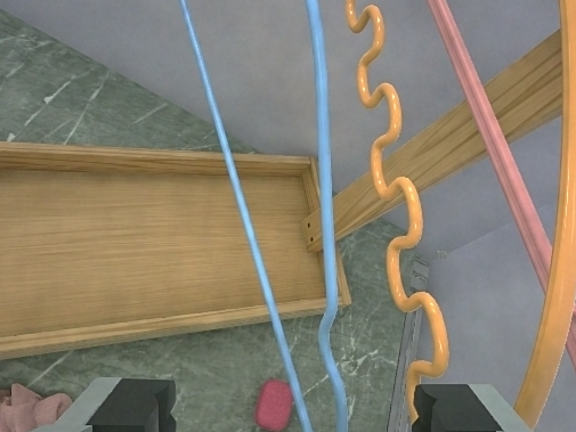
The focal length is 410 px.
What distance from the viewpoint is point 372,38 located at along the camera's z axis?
17.85 inches

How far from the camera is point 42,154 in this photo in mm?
486

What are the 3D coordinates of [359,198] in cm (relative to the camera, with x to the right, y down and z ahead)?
(8.4, -2.0, 48.0)

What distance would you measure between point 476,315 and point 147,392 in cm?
61.5

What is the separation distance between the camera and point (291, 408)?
0.52 metres

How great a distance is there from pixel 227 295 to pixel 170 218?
127 millimetres

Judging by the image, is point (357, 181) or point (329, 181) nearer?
point (329, 181)

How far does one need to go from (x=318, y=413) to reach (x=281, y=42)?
0.47m

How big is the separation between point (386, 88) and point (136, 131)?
0.47m

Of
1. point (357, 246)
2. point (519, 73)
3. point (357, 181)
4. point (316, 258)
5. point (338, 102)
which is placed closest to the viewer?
point (519, 73)

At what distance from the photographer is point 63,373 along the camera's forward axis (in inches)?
17.82

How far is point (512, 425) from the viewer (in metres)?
0.07

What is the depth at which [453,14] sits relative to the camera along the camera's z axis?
405mm

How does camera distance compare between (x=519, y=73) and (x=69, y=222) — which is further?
(x=69, y=222)

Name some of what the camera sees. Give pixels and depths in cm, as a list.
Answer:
- orange hanger (572,172): 12.1 cm
- small red block (276,417): 48.7 cm

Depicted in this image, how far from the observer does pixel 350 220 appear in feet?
1.64

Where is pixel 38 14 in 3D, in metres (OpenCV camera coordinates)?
(-0.349, -0.283, 0.586)

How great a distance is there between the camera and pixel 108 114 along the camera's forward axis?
0.59 meters
